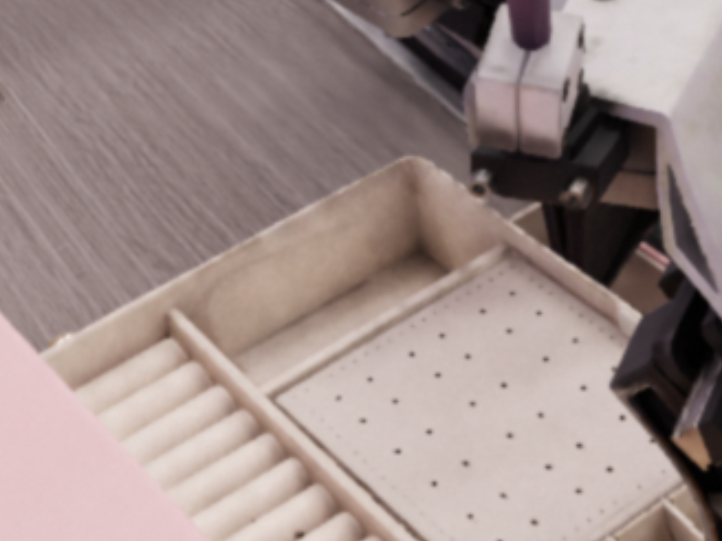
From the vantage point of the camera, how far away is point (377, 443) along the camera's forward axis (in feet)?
1.631

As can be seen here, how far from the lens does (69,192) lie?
0.727 metres

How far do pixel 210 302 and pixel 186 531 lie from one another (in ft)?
0.996

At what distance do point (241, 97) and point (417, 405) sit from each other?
0.295 metres

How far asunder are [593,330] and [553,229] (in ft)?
0.209

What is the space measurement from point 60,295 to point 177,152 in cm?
9.8

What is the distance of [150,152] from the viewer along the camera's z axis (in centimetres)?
74.3

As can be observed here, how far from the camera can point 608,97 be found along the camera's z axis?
304mm

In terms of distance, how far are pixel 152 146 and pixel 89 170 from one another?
30 mm

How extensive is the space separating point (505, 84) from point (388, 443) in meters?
0.230

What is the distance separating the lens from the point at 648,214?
578 millimetres

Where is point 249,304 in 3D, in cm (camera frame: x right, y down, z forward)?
(-3.7, 1.1, 56.9)

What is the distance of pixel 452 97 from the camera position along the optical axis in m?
0.752

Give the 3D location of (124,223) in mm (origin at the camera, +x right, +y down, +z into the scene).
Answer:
(-99, -20, 708)

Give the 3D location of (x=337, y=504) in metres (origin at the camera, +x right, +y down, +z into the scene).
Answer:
(-0.007, 0.067, 0.493)

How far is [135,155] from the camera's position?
0.743 metres

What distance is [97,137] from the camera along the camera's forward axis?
0.756m

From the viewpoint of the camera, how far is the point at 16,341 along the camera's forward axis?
0.949 ft
